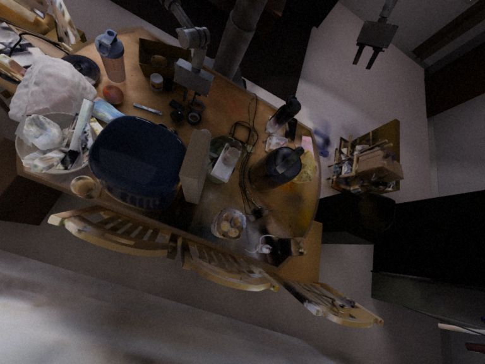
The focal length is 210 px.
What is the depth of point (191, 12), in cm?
209.4
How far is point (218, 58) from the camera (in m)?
1.320
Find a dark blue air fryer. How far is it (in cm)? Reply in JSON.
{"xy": [132, 170], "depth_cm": 54.6}
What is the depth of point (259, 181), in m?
0.933
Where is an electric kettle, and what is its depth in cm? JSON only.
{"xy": [281, 158], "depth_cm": 81.8}
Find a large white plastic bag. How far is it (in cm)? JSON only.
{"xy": [60, 83], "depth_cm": 69.1}
